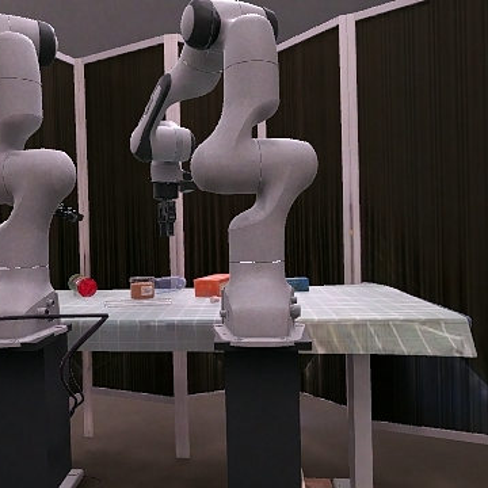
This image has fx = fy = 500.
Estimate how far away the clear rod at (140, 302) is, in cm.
143.4
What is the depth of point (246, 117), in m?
0.953
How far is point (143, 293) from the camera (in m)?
1.596
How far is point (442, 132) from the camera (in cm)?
173.2
